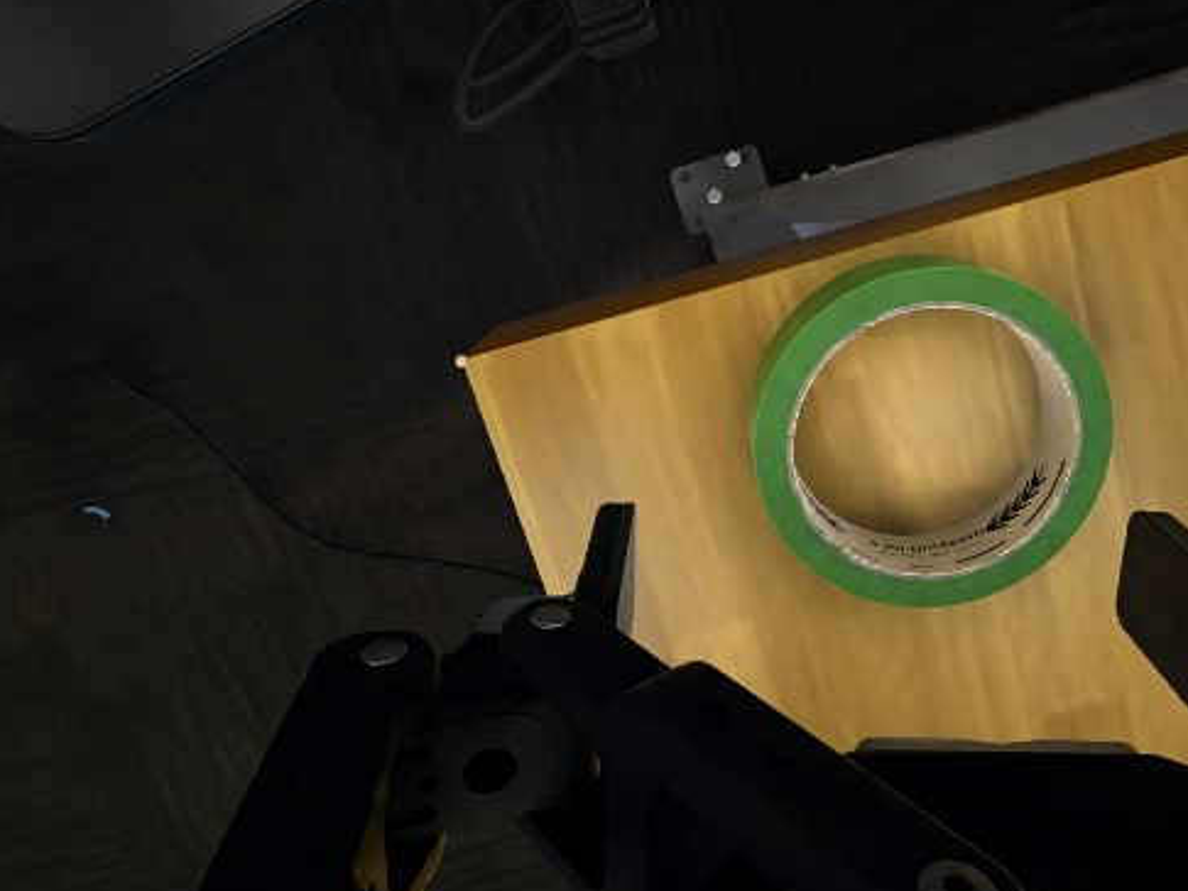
How far from the camera would you say the green tape roll is? 25.7 cm
For the green tape roll, is its width over 20 cm? No
